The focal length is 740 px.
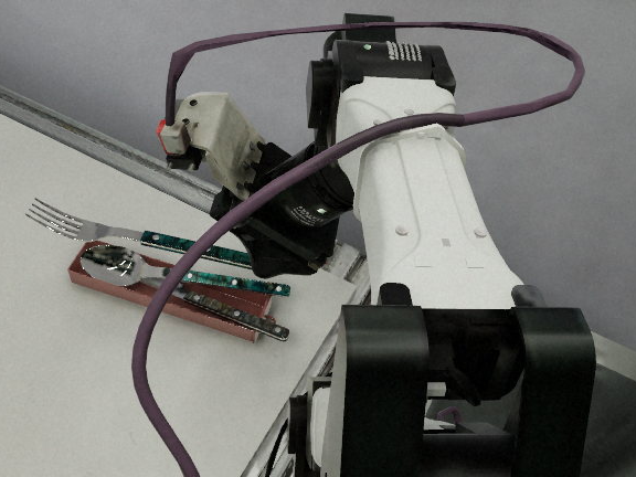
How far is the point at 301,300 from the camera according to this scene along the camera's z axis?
2.586 feet

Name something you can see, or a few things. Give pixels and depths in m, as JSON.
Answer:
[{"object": "brown handled utensil", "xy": [219, 307], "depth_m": 0.742}, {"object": "teal handled utensil", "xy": [92, 228], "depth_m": 0.671}, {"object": "teal handled spoon", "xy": [127, 272], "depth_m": 0.773}]

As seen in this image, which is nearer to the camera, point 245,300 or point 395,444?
point 395,444

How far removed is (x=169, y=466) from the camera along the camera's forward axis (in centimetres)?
66.6

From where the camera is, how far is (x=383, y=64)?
0.426 metres

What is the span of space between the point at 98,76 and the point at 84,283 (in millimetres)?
284

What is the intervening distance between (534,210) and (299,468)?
0.351m

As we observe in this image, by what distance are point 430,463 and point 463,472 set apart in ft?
0.043

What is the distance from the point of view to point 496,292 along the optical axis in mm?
281

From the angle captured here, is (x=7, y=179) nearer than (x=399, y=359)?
No

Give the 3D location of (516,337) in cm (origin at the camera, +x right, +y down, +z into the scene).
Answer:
(7.5, 3.8, 27.8)

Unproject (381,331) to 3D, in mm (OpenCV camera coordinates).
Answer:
(22, 33, 257)

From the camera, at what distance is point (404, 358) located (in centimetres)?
25.4

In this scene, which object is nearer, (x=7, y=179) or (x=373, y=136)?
(x=373, y=136)

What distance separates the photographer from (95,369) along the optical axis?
0.717 metres

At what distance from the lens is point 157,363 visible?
0.727m

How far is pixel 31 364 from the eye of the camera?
714 millimetres

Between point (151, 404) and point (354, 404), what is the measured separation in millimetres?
126
